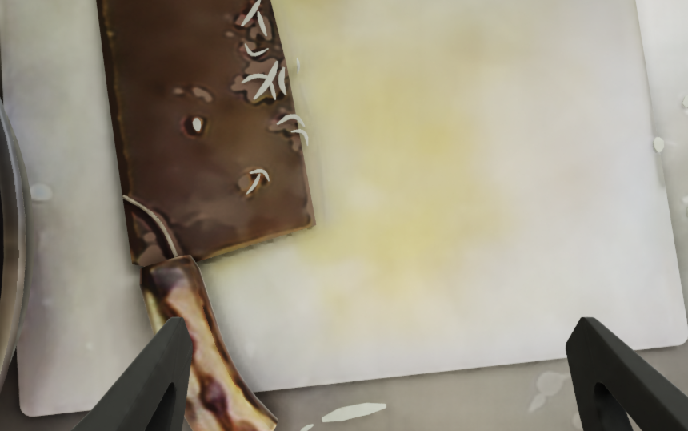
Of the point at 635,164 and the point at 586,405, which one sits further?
the point at 635,164

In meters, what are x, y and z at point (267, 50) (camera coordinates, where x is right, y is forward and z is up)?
(-0.049, 0.304, 0.105)

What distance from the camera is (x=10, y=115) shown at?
0.984ft

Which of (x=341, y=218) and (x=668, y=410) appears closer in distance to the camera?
(x=668, y=410)

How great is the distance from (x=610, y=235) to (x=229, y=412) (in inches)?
9.99

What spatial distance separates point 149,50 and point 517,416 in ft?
1.065

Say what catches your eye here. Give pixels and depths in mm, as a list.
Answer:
- dark cleaver (178, 51): 300 mm

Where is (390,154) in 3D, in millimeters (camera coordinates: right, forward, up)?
(30, 306, 39)

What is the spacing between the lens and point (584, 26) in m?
0.313

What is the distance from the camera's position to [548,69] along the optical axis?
311mm

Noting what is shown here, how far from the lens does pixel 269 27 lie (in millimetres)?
305

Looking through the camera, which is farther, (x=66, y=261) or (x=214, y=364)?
(x=66, y=261)

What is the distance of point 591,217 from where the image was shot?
308mm

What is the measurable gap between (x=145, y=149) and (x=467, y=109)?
0.204 metres

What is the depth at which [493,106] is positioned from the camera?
1.015 feet

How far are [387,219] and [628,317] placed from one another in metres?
0.161

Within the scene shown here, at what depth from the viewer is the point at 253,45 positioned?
304mm

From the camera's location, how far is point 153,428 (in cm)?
11.2
